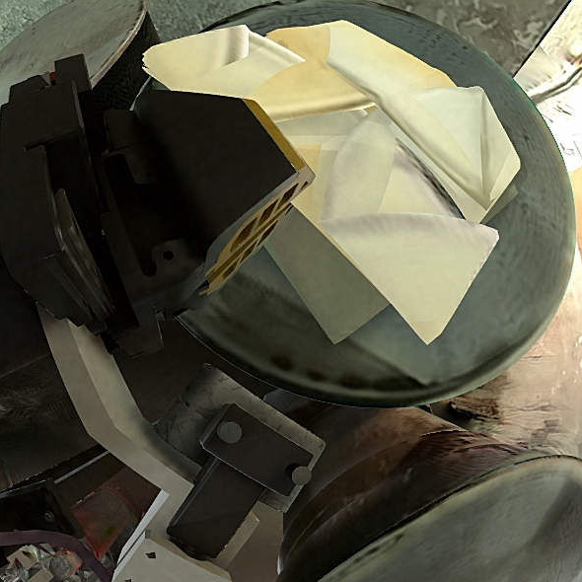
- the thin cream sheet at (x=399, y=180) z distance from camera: 0.138 m
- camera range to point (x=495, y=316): 0.169 m
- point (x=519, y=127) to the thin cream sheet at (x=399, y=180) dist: 0.192 m
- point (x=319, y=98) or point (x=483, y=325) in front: point (x=319, y=98)
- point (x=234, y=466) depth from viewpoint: 0.055 m
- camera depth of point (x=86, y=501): 0.814 m
